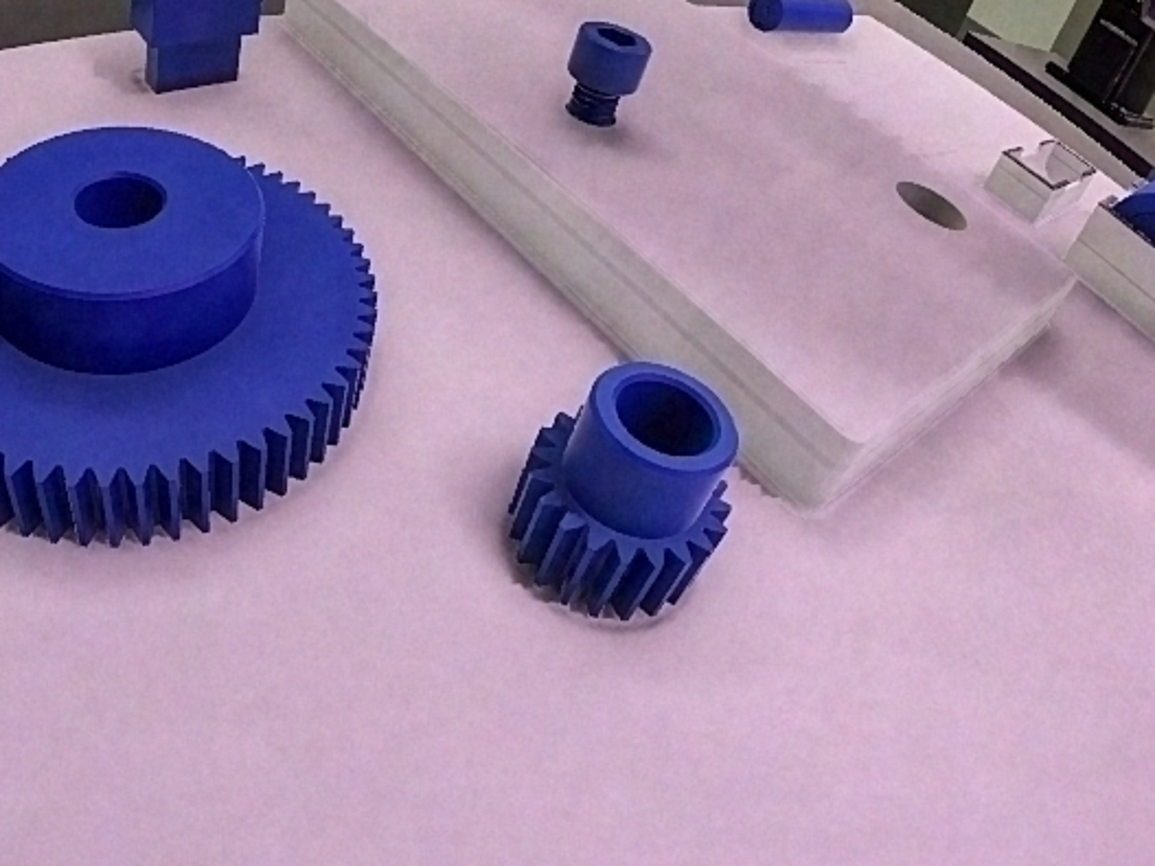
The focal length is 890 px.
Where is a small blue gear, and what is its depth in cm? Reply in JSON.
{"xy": [584, 503], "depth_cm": 8.7}
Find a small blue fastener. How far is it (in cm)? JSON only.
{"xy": [597, 62], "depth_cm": 13.8}
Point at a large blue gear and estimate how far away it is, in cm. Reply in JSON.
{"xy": [167, 384], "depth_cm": 8.3}
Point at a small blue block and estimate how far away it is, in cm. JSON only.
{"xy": [174, 1], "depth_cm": 12.9}
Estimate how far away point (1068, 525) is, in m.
0.127
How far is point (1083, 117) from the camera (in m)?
0.425
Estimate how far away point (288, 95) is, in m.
0.152
